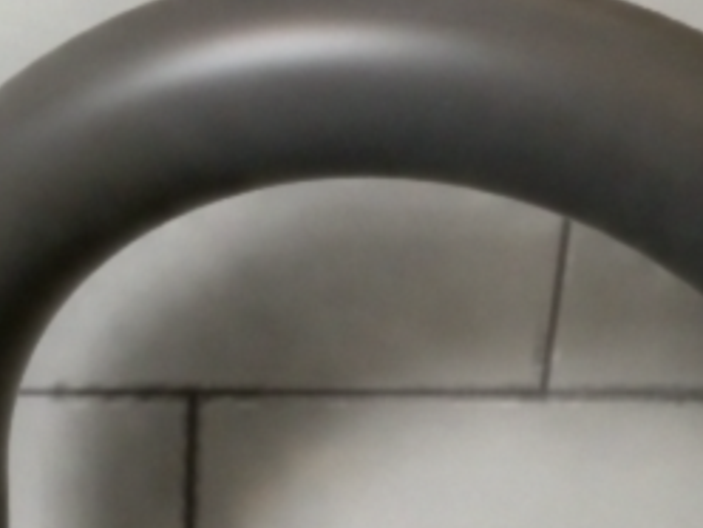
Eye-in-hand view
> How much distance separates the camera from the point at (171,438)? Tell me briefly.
17.6 centimetres or so.
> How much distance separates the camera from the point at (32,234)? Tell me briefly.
11.4 centimetres or so.
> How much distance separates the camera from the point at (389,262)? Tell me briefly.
16.8 centimetres or so.
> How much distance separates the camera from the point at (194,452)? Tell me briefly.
17.7 centimetres or so.
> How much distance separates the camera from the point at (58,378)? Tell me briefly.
17.0 centimetres or so.
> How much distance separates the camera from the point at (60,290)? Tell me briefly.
12.1 centimetres or so.
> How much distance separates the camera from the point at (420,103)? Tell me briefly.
10.2 centimetres from the camera.
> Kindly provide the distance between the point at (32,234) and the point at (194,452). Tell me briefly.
approx 7.0 centimetres
